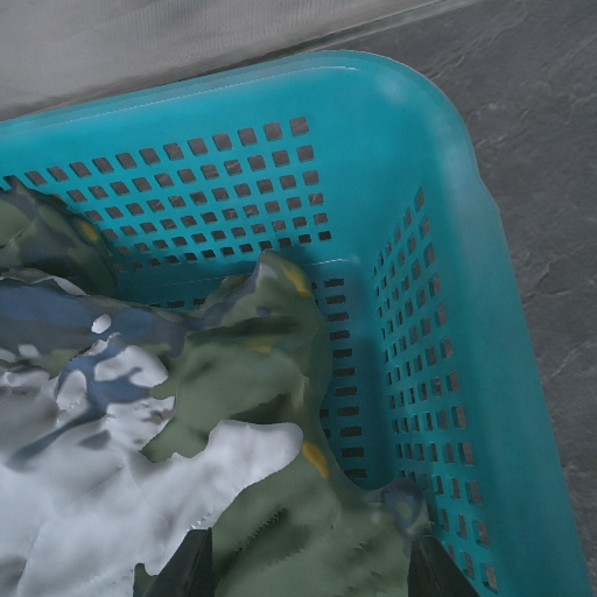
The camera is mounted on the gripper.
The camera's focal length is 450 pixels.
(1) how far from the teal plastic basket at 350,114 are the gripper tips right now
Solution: approx. 0.144 m
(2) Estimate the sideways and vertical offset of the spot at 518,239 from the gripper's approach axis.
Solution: right: 0.108 m, up: 0.018 m
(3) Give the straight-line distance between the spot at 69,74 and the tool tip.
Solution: approx. 0.356 m
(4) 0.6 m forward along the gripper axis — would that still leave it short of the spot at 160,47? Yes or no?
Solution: no
